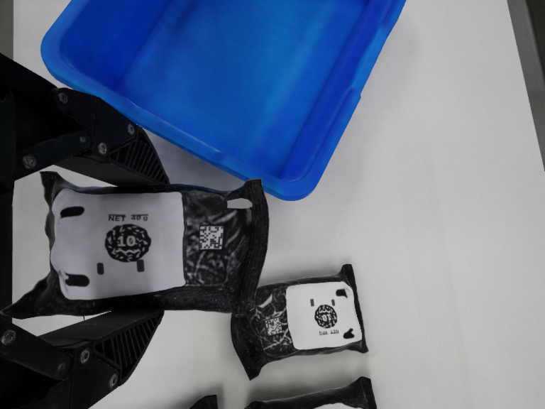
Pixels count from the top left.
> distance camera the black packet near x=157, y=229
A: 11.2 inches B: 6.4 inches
B
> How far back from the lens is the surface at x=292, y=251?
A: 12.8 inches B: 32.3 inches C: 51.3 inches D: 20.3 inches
A
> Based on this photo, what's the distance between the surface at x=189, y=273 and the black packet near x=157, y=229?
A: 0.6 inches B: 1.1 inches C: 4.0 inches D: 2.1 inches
B
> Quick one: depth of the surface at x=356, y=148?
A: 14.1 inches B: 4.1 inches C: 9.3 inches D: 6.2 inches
A
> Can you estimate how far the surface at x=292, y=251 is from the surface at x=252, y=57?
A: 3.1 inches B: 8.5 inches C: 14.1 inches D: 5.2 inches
B
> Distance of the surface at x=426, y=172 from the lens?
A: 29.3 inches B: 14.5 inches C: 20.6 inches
B
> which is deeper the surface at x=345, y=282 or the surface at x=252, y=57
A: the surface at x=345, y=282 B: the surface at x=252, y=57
B
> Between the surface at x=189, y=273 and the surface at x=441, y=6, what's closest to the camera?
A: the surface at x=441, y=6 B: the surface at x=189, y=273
B
